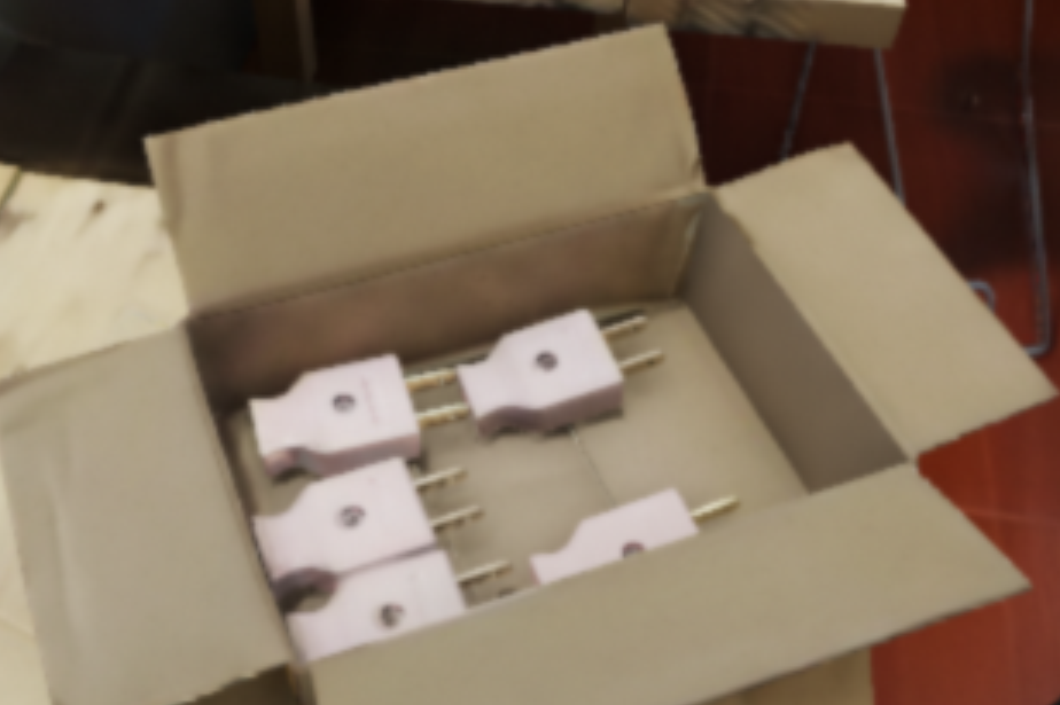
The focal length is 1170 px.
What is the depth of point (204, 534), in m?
0.261
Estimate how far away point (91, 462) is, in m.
0.271
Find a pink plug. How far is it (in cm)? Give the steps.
Location: (297, 541)
Edge pixels: (345, 474), (384, 567)
Span in pixels = √((384 − 345)² + (567 − 474)²) = 101 px
Actual span ≈ 2.7 cm
Depth = focal length × actual span ÷ span in pixels = 1170 × 2.7 ÷ 101 = 31.3 cm
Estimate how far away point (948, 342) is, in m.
0.293
